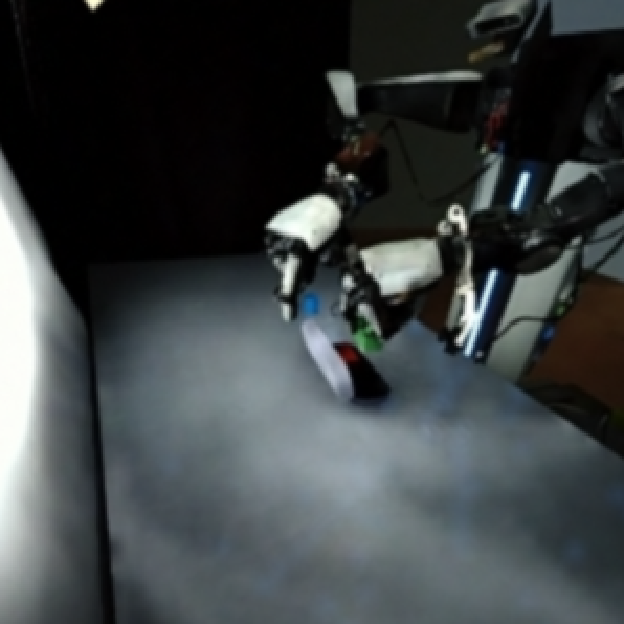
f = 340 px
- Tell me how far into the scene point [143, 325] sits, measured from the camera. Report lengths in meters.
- In this image, the depth of point [143, 325] is roughly 0.691 m.
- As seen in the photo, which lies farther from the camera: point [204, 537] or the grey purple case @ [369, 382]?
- From the camera's viewpoint, the farther of point [204, 537] and the grey purple case @ [369, 382] is the grey purple case @ [369, 382].
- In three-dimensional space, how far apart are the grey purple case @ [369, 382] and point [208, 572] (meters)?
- In the real scene, the grey purple case @ [369, 382] and point [208, 572] are separated by 0.341 m, point to point.
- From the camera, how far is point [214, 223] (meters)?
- Point [214, 223] appears at a camera distance of 1.231 m.
